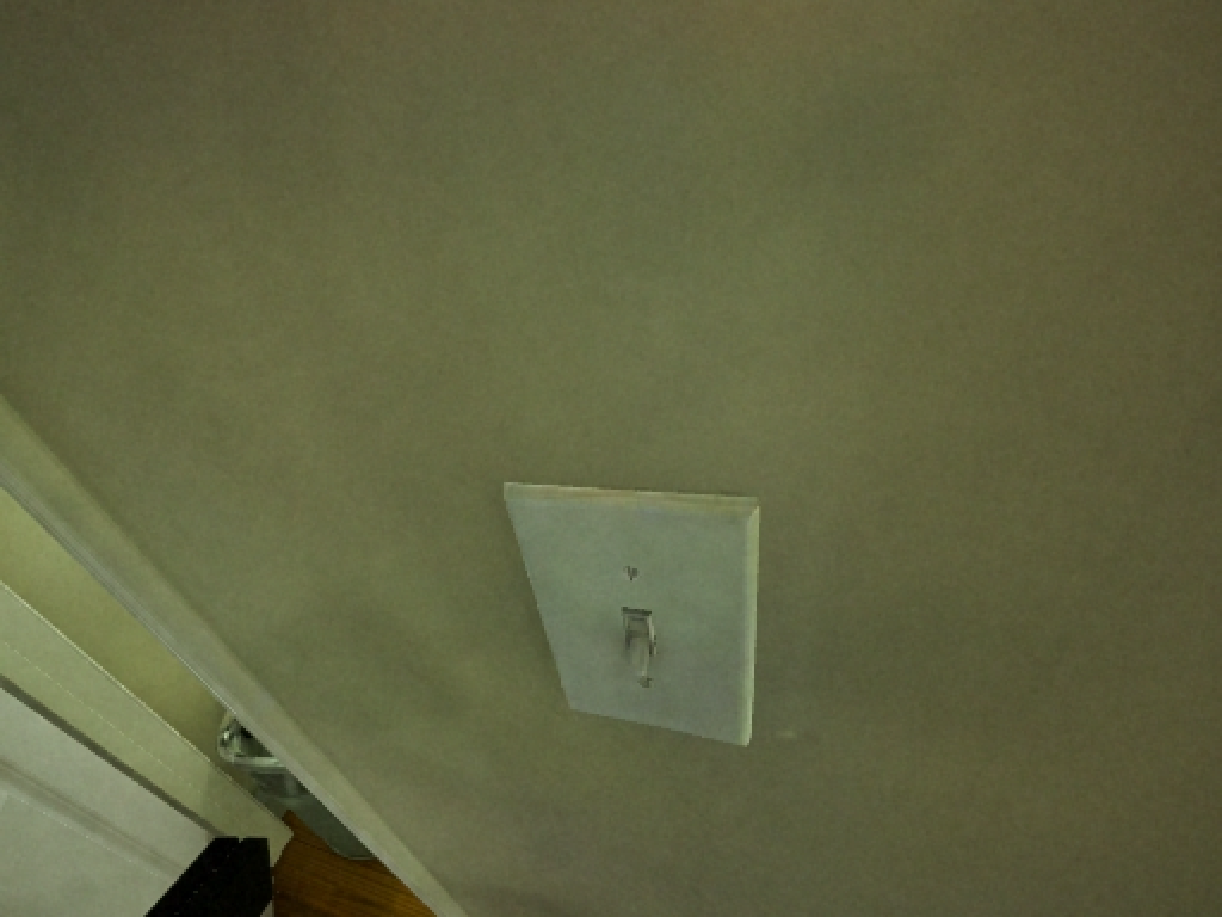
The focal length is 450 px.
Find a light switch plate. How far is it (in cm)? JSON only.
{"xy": [583, 533], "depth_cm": 14.4}
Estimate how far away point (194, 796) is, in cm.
105.4
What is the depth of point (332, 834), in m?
1.173
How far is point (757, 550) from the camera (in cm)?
13.3
